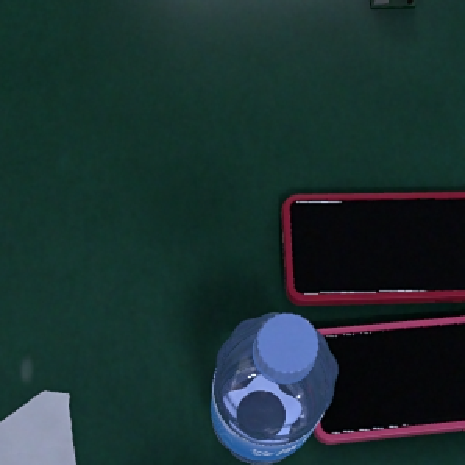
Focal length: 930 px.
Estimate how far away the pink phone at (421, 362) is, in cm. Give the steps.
Physical size ≈ 7.8 cm
Endpoints: (418, 320), (428, 433)
Size in pixels = √((428 - 418)² + (433 - 320)²) = 113 px
Distance from the camera = focal length × physical size / size in pixels = 930 × 7.8 / 113 = 64.2 cm
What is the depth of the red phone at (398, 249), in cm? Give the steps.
Physical size ≈ 8.4 cm
Endpoints: (397, 193), (400, 304)
Size in pixels = √((400 - 397)² + (304 - 193)²) = 111 px
Distance from the camera = focal length × physical size / size in pixels = 930 × 8.4 / 111 = 70.4 cm
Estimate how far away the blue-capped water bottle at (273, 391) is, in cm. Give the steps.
Physical size ≈ 7.0 cm
Endpoints: (217, 354), (319, 422)
Size in pixels = √((319 - 217)² + (422 - 354)²) = 123 px
Distance from the camera = focal length × physical size / size in pixels = 930 × 7.0 / 123 = 52.9 cm
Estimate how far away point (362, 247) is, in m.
0.675
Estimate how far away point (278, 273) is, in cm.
67.6
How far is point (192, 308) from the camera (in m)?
0.660
